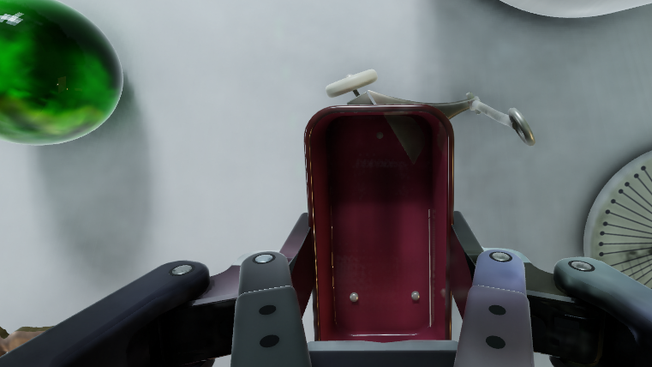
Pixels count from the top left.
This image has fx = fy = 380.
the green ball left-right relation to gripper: Left
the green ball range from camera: 152 millimeters
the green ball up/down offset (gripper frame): Up: 61 millimeters
